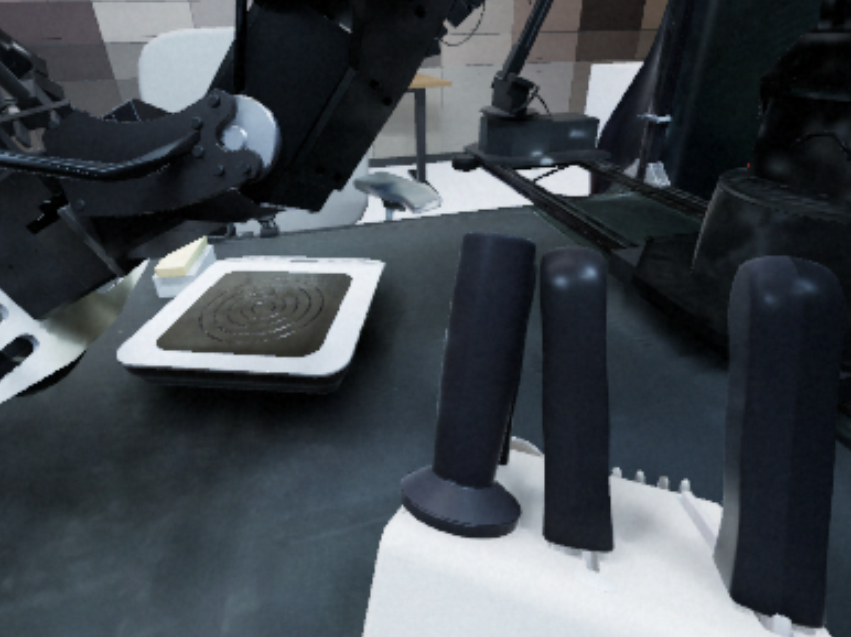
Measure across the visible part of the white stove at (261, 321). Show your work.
True size ≈ 15.5 cm
Endpoints: (154, 315), (363, 327)
Size in the image = √((363 − 154)² + (327 − 315)²) = 209 px
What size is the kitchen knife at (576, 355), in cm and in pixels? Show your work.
True size ≈ 5.3 cm
Endpoints: (575, 247), (578, 548)
Size in the image = √((578 − 575)² + (548 − 247)²) = 301 px
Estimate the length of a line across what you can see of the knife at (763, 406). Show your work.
True size ≈ 5.4 cm
Endpoints: (749, 608), (775, 255)
Size in the image = √((775 − 749)² + (608 − 255)²) = 354 px
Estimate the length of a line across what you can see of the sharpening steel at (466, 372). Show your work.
True size ≈ 5.4 cm
Endpoints: (458, 537), (474, 231)
Size in the image = √((474 − 458)² + (537 − 231)²) = 306 px
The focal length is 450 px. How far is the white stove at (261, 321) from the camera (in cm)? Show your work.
Distance from the camera = focal length × true size / size in the image = 450 × 15.5 / 209 = 33.4 cm
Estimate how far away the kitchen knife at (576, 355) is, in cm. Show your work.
Distance from the camera = focal length × true size / size in the image = 450 × 5.3 / 301 = 7.9 cm
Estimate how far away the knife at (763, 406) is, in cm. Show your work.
Distance from the camera = focal length × true size / size in the image = 450 × 5.4 / 354 = 6.9 cm
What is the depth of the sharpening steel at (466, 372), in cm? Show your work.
Distance from the camera = focal length × true size / size in the image = 450 × 5.4 / 306 = 7.9 cm
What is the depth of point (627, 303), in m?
0.393
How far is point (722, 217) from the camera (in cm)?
32.2
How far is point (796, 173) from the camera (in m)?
0.310
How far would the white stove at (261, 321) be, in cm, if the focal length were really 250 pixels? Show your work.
Distance from the camera = focal length × true size / size in the image = 250 × 15.5 / 209 = 18.5 cm
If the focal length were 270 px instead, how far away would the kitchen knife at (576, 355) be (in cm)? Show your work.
Distance from the camera = focal length × true size / size in the image = 270 × 5.3 / 301 = 4.8 cm
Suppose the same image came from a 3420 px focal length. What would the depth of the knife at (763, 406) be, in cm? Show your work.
Distance from the camera = focal length × true size / size in the image = 3420 × 5.4 / 354 = 52.2 cm
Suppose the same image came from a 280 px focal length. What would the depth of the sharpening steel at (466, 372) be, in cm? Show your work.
Distance from the camera = focal length × true size / size in the image = 280 × 5.4 / 306 = 4.9 cm
